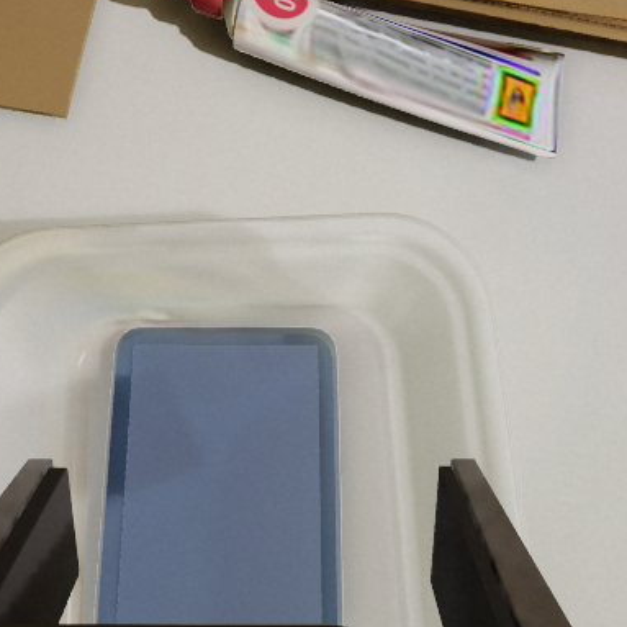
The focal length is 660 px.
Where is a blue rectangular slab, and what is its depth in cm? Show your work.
Position in the image: (246, 410)
Endpoints: (124, 484), (318, 484)
Size in pixels = 318 - 124 = 194 px
True size ≈ 5.2 cm
Distance = focal length · true size / size in pixels = 660 · 5.2 / 194 = 17.7 cm
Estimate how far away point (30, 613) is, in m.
0.097
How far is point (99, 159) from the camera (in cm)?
21.2
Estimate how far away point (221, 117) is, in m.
0.216
